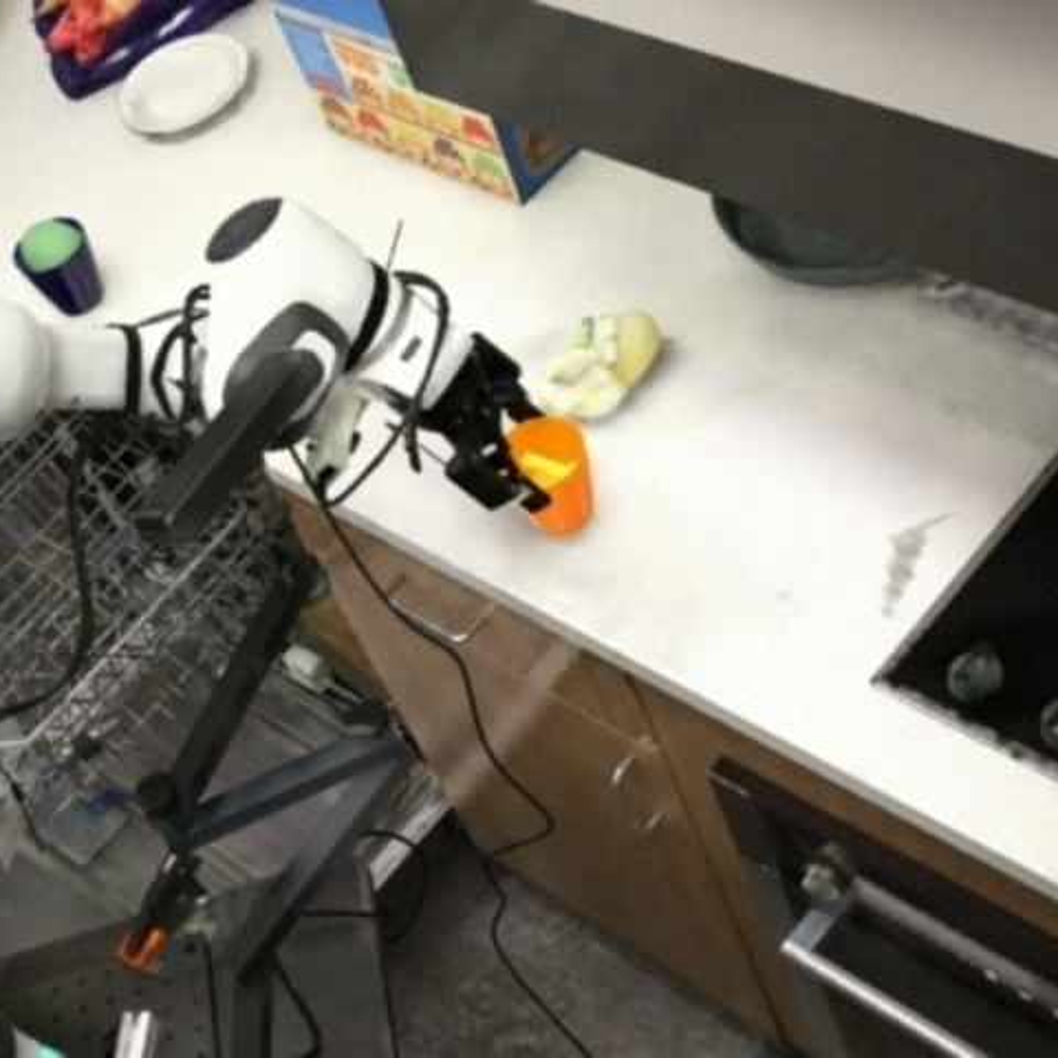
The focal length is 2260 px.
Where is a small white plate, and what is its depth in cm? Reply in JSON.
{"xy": [199, 69], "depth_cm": 247.6}
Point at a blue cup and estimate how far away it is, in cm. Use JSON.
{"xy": [76, 278], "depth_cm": 224.1}
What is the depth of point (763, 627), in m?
1.766
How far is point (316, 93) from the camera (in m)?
2.296
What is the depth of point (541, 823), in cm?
238.0
